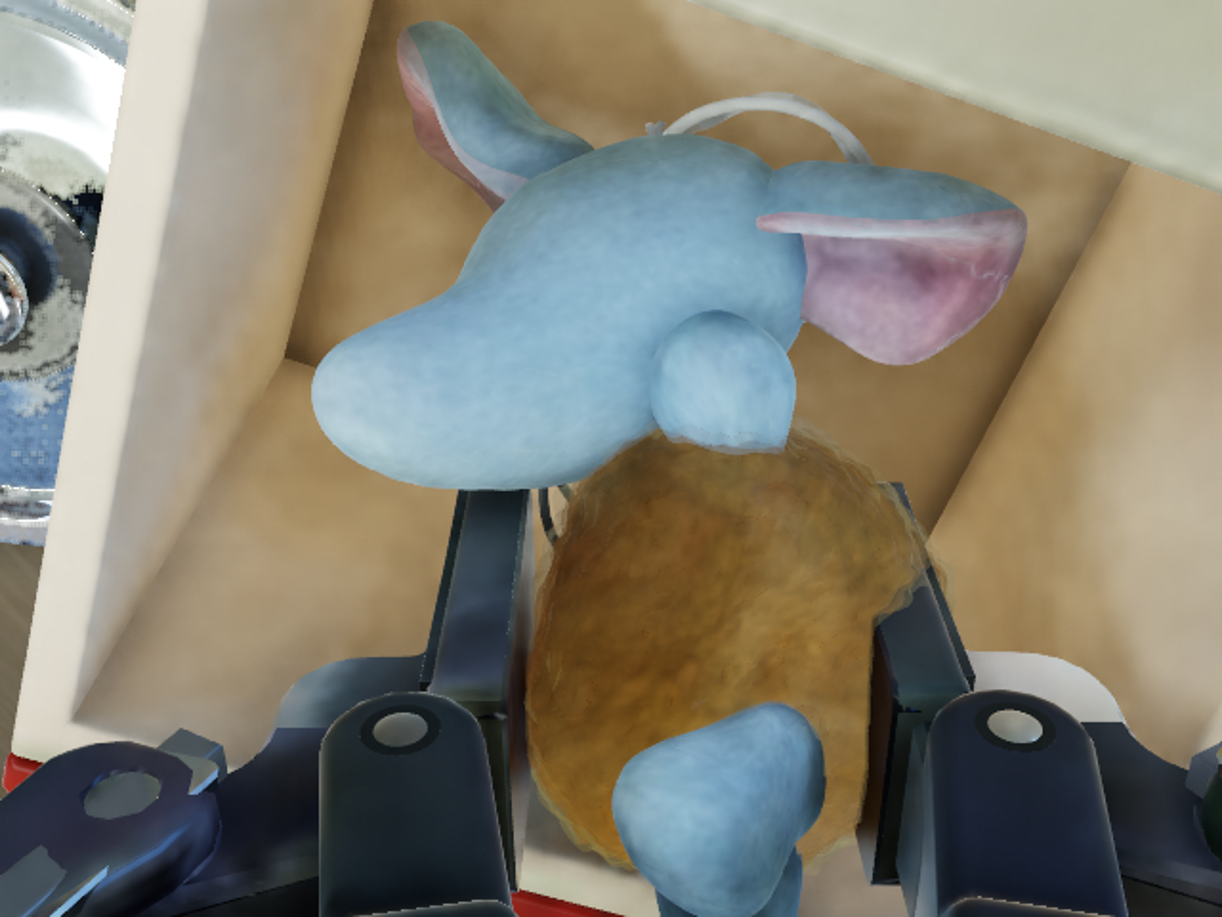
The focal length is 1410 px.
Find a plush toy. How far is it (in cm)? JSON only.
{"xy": [699, 451], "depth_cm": 12.5}
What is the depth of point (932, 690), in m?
0.112
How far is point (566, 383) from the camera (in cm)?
12.7
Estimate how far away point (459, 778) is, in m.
0.099
